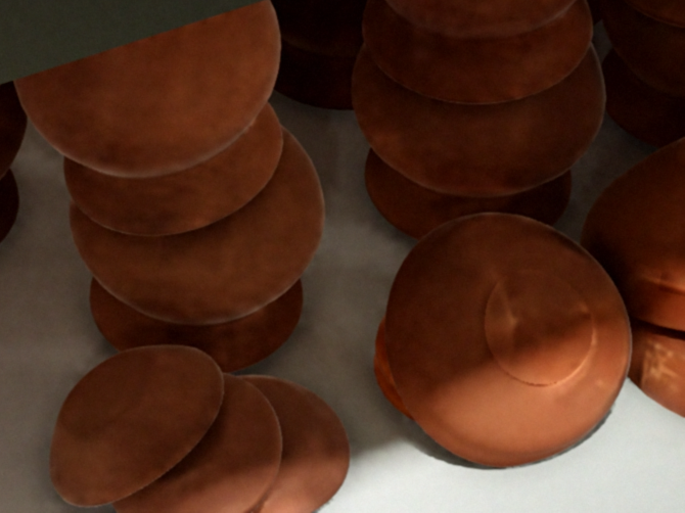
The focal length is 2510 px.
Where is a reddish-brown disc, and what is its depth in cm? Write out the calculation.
Position in the image: (154, 398)
Edge pixels: (52, 481), (209, 356)
Size in the image = sqrt((209 - 52)**2 + (481 - 356)**2) = 201 px
True size ~ 6.6 cm
Distance = focal length * true size / size in the image = 2510 * 6.6 / 201 = 82.4 cm
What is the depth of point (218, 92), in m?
0.77
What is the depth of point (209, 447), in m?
0.80
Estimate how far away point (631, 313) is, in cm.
85.4
